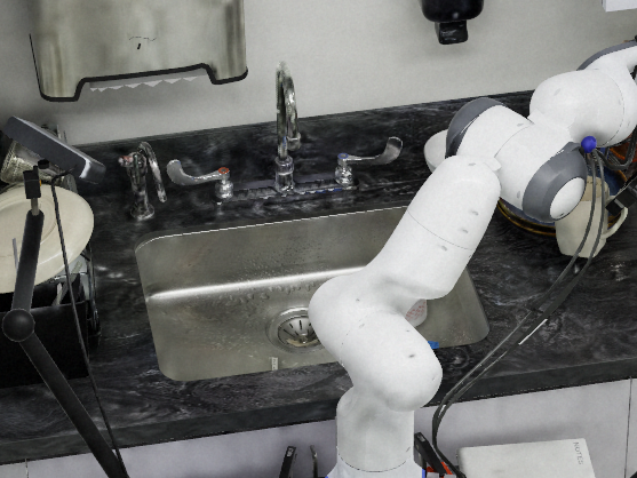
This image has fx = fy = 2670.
The distance between the lens and the faucet handle lever seen at (172, 170) is 14.5 feet.
The vector from the faucet handle lever seen at (172, 170) to the spot at (347, 212) has a length of 1.0 feet.
The spot at (347, 212) sits 14.7 feet from the camera.
The image puts the spot at (442, 41) at a depth of 14.4 feet.
The scene depth at the spot at (364, 100) is 14.9 feet.
Between the spot at (252, 40) and the spot at (380, 408), the one lying at greater depth is the spot at (252, 40).
From the lens, the spot at (413, 6) is about 14.6 feet away.
The spot at (21, 79) lies at roughly 14.4 feet from the camera.
